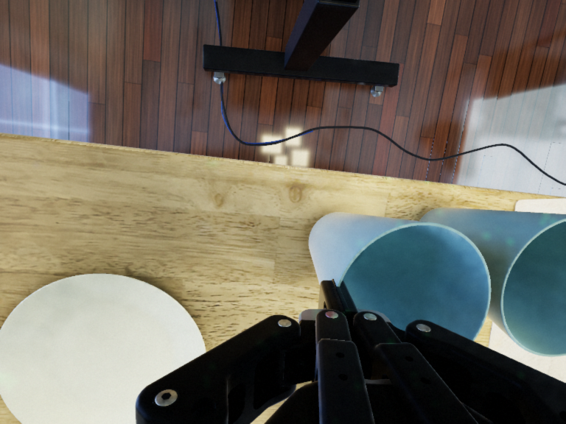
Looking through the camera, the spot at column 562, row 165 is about 132.3 centimetres away.
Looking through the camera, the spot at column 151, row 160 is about 26.2 centimetres away.
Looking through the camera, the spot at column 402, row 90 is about 118.1 centimetres away.
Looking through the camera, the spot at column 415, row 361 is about 9.1 centimetres away.
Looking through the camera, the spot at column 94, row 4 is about 101.0 centimetres away.
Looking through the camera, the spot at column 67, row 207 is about 26.1 centimetres away.
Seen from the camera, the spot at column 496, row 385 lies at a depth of 9.6 centimetres.
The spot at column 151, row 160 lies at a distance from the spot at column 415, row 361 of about 24.2 centimetres.
